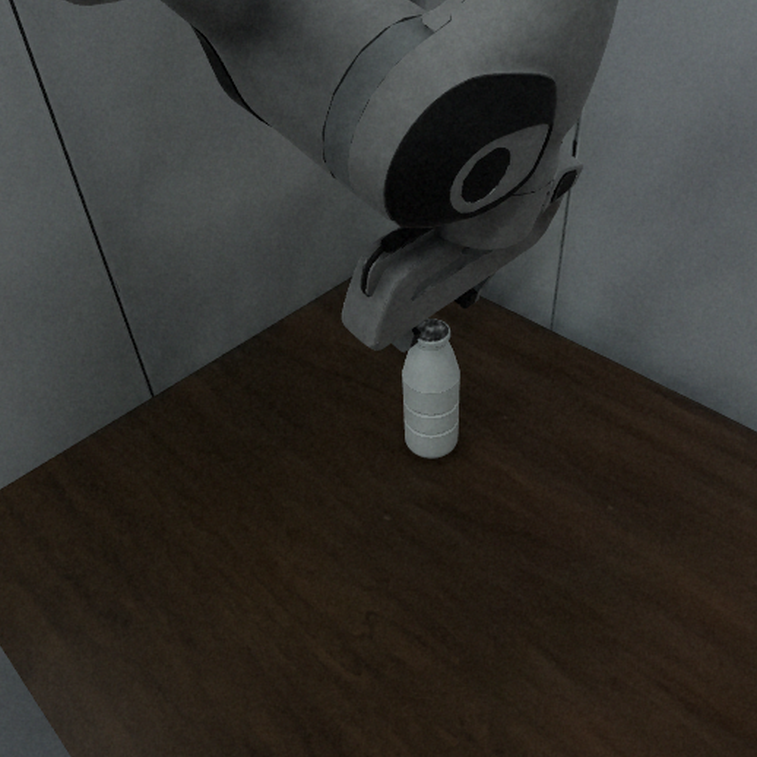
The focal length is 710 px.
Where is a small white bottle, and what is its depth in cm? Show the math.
Location: (425, 425)
Edge pixels: (403, 388), (458, 388)
Apparent size = 458 - 403 = 55 px
True size: about 4.8 cm
Depth = focal length * true size / apparent size = 710 * 4.8 / 55 = 62.0 cm
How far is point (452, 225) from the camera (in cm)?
45.6
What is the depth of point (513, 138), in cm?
34.4
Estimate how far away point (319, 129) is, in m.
0.352
